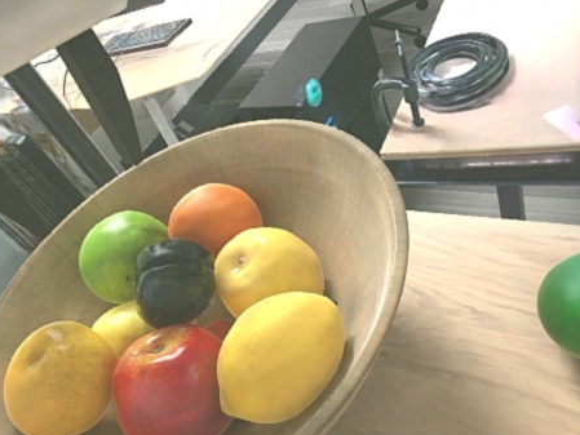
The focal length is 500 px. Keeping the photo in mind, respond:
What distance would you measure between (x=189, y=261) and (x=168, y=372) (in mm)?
75

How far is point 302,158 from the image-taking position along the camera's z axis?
0.402 metres

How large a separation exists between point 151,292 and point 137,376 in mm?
54

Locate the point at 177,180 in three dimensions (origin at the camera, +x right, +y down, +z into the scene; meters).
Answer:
(-0.102, -0.034, 0.453)

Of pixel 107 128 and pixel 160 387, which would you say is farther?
pixel 107 128

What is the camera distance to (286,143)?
0.408 metres

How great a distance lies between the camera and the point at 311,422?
0.726ft

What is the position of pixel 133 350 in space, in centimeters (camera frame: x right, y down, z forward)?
(-10.1, 8.6, 32.2)

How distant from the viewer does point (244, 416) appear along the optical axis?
0.933 ft

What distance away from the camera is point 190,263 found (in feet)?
1.115

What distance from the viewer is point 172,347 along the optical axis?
12.27 inches

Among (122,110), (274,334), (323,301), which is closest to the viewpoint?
(274,334)

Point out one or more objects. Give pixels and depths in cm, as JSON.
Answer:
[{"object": "yellow lemon", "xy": [271, 336], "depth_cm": 27.9}, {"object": "red apple", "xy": [176, 385], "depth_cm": 29.6}, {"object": "keyboard", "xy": [159, 35], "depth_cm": 155.5}, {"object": "golden-yellow fruit", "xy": [57, 390], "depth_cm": 29.8}, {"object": "dark round fruit", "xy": [180, 287], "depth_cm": 33.0}]

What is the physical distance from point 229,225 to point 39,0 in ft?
0.632

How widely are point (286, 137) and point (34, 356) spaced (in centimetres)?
23.8

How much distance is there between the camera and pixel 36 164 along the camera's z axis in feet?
5.560

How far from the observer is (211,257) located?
358 mm

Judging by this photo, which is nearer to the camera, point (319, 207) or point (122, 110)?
point (122, 110)
